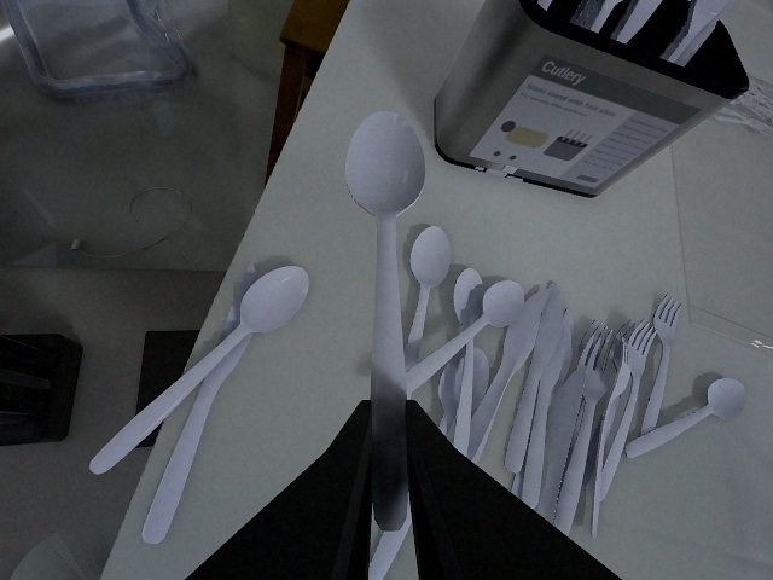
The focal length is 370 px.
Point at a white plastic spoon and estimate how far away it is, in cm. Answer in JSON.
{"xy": [379, 166], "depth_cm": 15.4}
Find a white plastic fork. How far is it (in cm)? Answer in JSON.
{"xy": [635, 380], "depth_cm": 28.8}
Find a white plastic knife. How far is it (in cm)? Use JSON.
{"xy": [565, 423], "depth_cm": 26.2}
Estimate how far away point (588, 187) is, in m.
0.350
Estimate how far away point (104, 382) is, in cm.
64.2
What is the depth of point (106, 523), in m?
0.250
